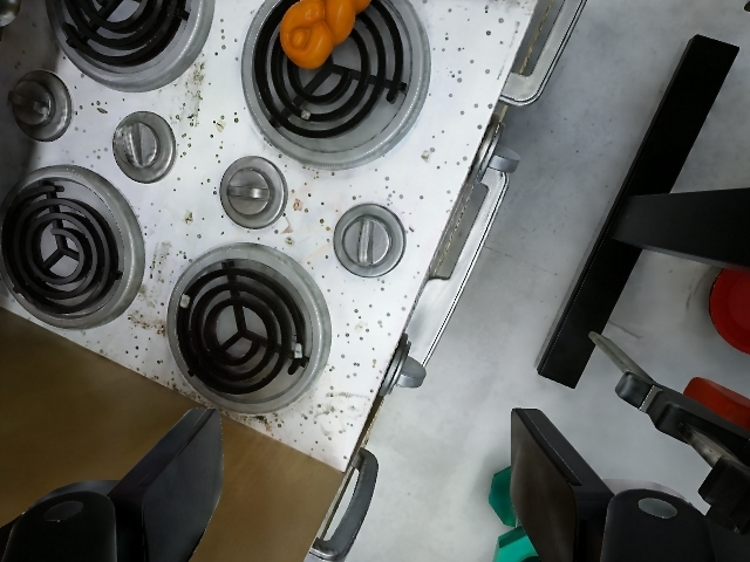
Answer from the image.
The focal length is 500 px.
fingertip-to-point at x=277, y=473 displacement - Left by 6.9 cm, then down by 13.1 cm, then forward by 22.9 cm
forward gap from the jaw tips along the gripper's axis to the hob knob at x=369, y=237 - 22.8 cm
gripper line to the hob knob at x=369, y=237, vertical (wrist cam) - Up by 4.1 cm
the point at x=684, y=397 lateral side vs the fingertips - Right
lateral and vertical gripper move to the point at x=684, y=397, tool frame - Right by 17.1 cm, then down by 4.4 cm
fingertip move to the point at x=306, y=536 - Left by 4.1 cm, then down by 14.7 cm, then forward by 17.9 cm
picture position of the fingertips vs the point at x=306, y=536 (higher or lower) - Higher
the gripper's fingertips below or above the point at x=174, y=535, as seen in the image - Above
